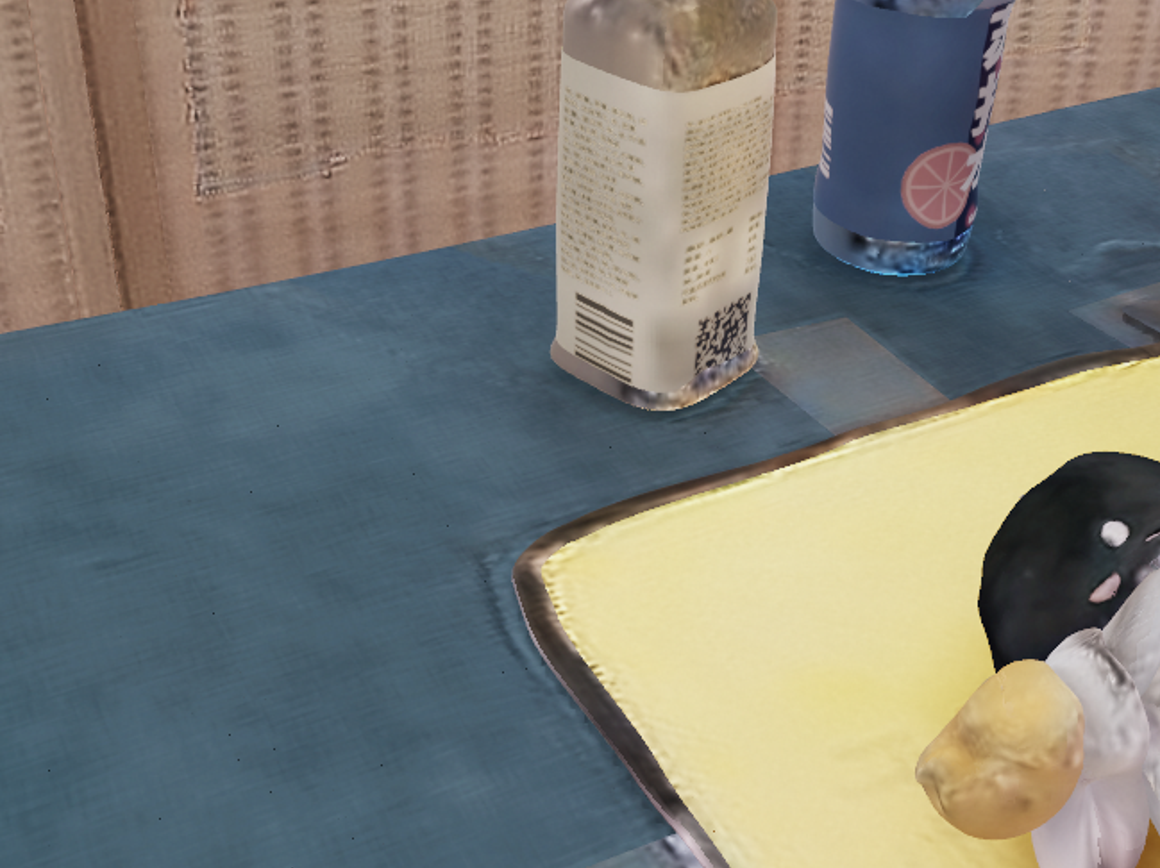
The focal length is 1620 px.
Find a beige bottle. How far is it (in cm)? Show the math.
Location: (703, 166)
Edge pixels: (558, 173), (768, 184)
Apparent size = √((768 − 558)² + (184 − 173)²) = 210 px
Actual size ≈ 7.1 cm
Distance = focal length × actual size / apparent size = 1620 × 7.1 / 210 = 54.8 cm
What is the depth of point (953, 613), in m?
0.475
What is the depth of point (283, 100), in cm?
120.3
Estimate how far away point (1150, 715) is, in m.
0.384
